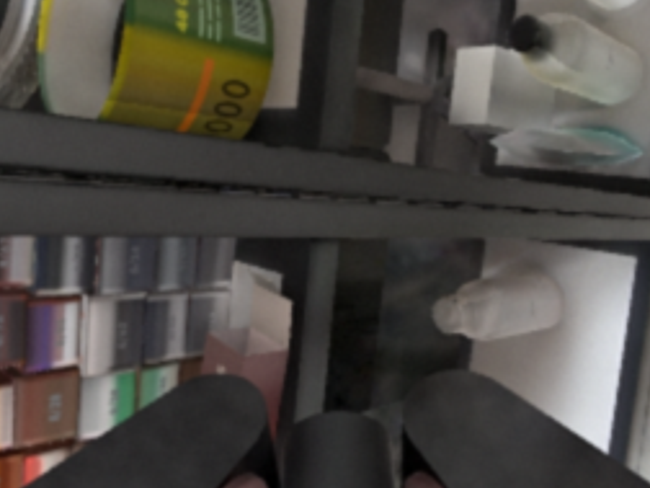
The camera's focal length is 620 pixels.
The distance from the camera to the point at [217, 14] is 39 cm.
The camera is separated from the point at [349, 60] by 39 cm.
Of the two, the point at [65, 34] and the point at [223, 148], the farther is the point at [65, 34].
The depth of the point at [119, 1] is 47 cm.
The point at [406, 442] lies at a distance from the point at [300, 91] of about 32 cm.
